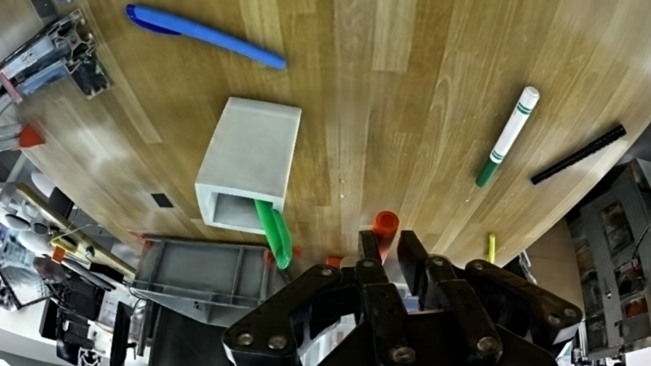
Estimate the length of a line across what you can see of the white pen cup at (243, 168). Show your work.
Actual size ≈ 11.4 cm
Opposite edges: (232, 229), (257, 100)
Size in pixels = √((257 − 232)² + (229 − 100)²) = 131 px
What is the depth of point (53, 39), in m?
0.127
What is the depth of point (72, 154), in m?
0.306
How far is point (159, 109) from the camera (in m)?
0.249
